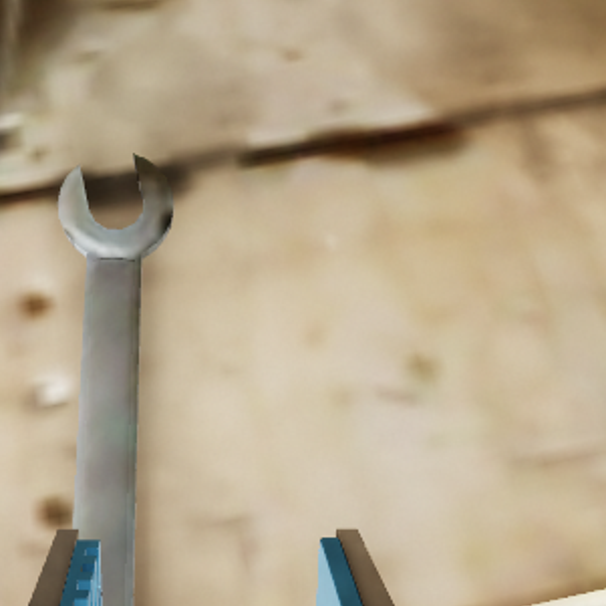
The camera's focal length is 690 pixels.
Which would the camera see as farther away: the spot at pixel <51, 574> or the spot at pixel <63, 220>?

spot at pixel <63, 220>

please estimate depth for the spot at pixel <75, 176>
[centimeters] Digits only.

15

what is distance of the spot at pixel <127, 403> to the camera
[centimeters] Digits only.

14

